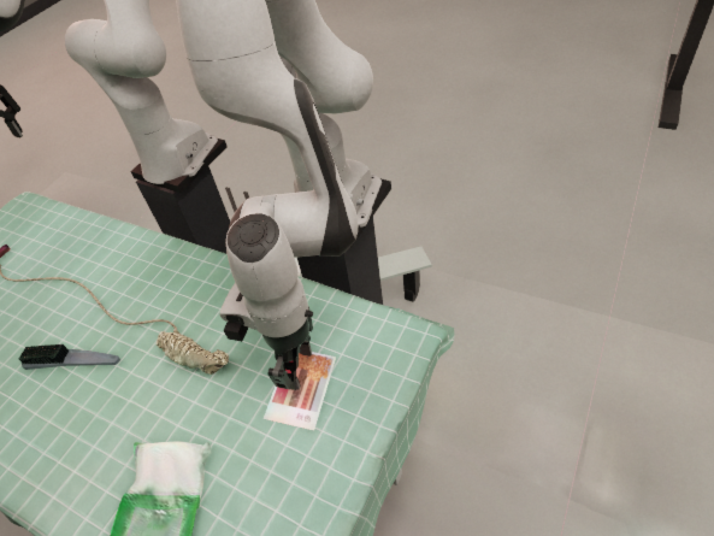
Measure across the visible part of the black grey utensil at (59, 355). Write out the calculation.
Physical span ≈ 17.0 cm
Endpoints: (18, 358), (105, 353)
Apparent span = √((105 - 18)² + (358 - 353)²) = 87 px
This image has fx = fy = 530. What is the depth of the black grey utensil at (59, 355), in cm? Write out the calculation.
Depth = focal length · physical span / apparent span = 530 · 17.0 / 87 = 103.6 cm
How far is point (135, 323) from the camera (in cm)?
107.8
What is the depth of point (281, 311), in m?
0.735
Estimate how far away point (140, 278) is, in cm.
117.0
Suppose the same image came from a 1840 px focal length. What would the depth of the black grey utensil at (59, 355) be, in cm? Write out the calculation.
Depth = focal length · physical span / apparent span = 1840 · 17.0 / 87 = 359.5 cm
